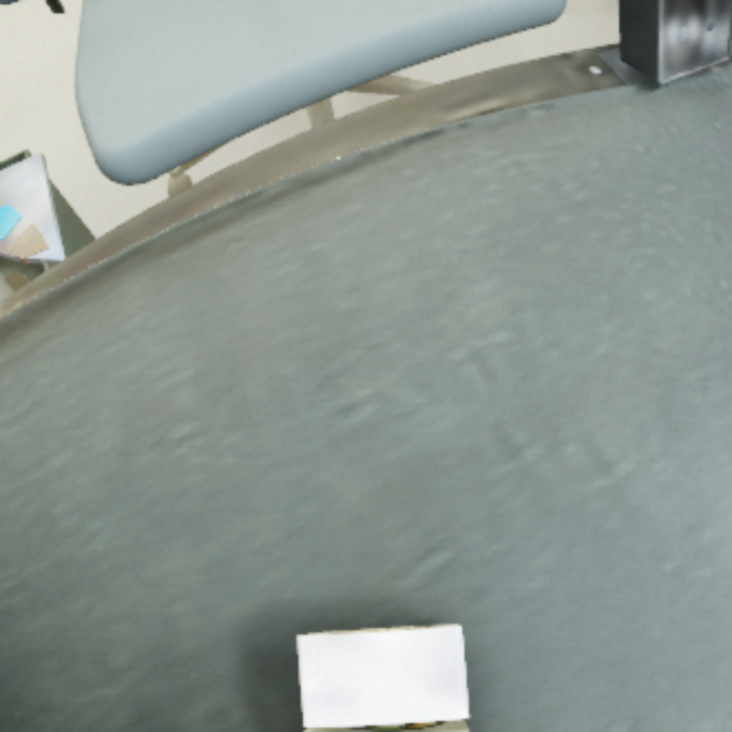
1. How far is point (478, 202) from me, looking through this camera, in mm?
219 mm
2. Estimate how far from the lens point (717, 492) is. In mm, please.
172 mm
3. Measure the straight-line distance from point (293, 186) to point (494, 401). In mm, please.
109 mm
